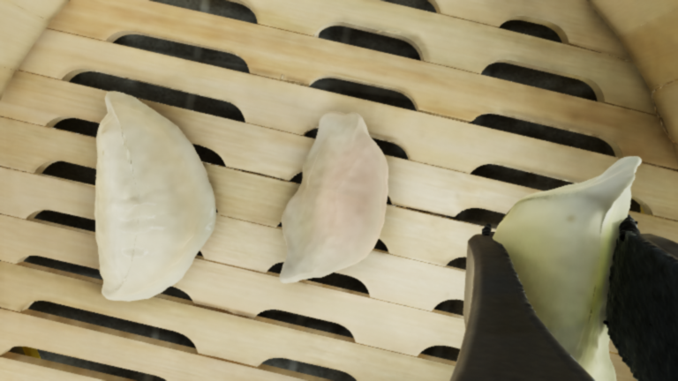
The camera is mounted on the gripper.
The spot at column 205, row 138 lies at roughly 17 centimeters from the camera.
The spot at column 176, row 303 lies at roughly 17 centimeters from the camera.
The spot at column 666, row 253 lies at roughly 10 centimeters from the camera.
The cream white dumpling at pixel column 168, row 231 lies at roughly 15 centimeters from the camera.
